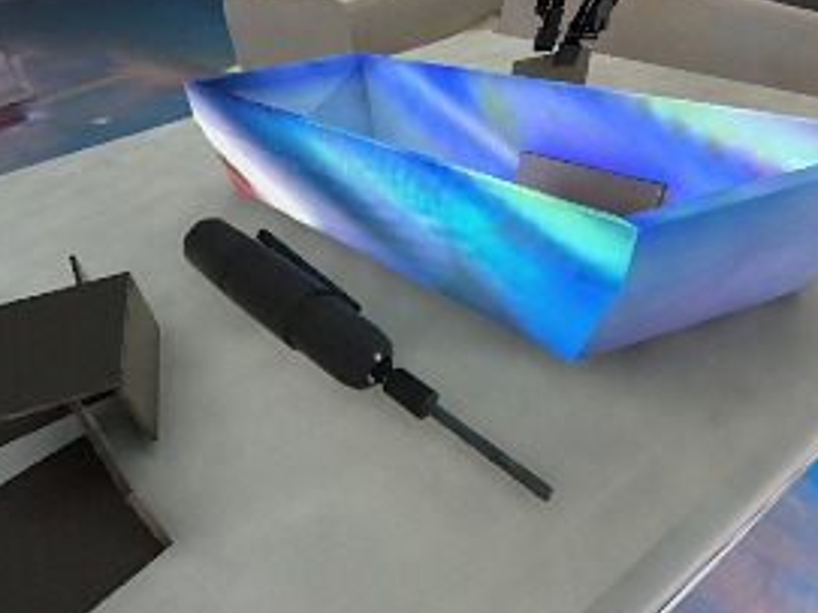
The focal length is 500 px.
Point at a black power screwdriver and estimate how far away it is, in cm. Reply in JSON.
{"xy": [309, 312], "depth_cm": 22.9}
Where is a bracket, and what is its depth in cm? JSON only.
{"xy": [37, 569], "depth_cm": 18.2}
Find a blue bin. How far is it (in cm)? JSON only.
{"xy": [608, 279], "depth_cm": 18.5}
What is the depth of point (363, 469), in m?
0.199
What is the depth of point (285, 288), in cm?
24.0
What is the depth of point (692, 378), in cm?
21.5
